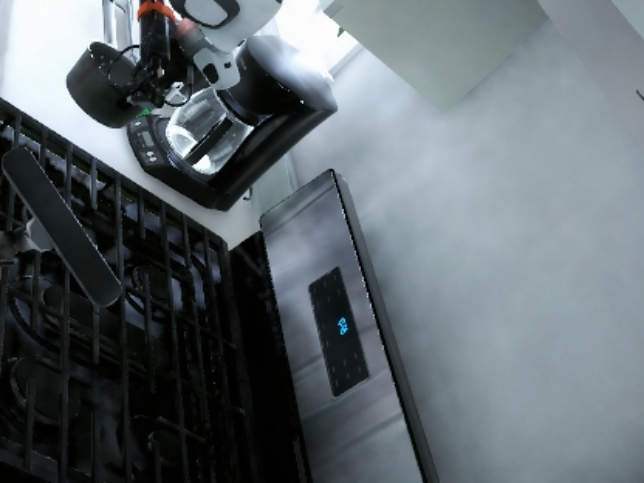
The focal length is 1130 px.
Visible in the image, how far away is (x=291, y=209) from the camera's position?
6.655 ft

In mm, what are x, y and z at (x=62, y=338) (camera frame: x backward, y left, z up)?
(-1545, 353, -132)

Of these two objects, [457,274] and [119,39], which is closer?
[457,274]

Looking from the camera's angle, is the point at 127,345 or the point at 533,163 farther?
the point at 533,163

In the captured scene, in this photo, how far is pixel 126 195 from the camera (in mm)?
2031

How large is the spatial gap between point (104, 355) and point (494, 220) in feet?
2.146

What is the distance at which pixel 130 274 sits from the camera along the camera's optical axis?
6.211ft

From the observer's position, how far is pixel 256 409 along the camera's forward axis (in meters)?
1.811

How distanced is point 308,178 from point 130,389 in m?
0.781

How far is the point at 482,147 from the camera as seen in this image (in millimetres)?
1953

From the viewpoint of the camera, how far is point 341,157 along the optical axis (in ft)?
7.500

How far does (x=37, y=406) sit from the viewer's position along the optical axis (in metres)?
1.469

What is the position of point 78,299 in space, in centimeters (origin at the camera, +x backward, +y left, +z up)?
(-168.9, 36.4, -8.6)

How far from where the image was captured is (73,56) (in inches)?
87.72

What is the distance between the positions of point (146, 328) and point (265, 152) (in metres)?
0.565

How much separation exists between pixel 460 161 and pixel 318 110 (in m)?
0.303

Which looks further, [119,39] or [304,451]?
[119,39]
